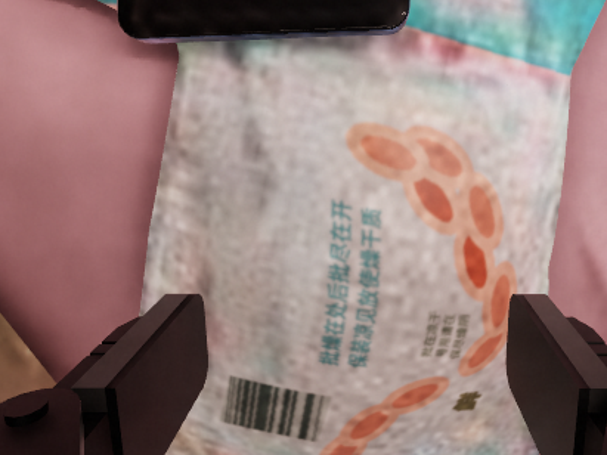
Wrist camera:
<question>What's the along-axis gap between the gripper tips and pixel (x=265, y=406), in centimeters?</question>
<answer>3.7 cm</answer>
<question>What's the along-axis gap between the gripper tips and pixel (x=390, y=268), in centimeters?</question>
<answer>2.7 cm</answer>
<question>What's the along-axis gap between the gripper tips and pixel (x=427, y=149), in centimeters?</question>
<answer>3.4 cm</answer>
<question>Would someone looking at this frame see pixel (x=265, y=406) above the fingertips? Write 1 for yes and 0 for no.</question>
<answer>0</answer>
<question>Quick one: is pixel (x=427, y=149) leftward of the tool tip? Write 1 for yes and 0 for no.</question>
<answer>0</answer>
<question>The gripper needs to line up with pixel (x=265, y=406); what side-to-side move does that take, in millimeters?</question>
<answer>30 mm to the left</answer>
